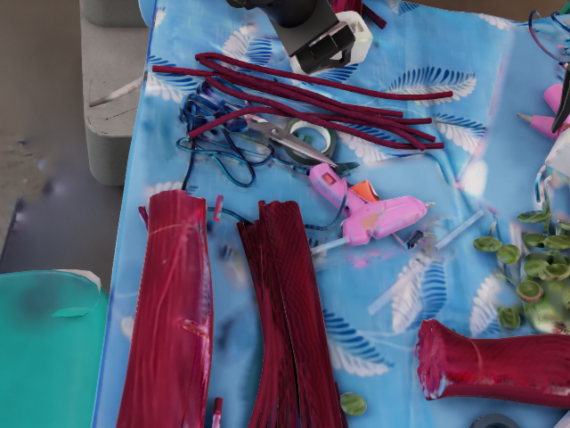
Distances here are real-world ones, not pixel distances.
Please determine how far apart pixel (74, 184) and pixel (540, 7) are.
Approximately 149.8 centimetres.
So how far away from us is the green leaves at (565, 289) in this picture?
Approximately 73.4 centimetres.
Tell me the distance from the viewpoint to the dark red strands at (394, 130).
Approximately 81.1 centimetres.
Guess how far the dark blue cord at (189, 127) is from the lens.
Approximately 75.7 centimetres.
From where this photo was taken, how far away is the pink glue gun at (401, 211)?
Approximately 73.8 centimetres.
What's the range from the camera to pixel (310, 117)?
Approximately 78.0 centimetres.
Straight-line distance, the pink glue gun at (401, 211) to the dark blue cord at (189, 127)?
Approximately 25.3 centimetres.
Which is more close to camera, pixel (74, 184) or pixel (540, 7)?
Pixel (74, 184).
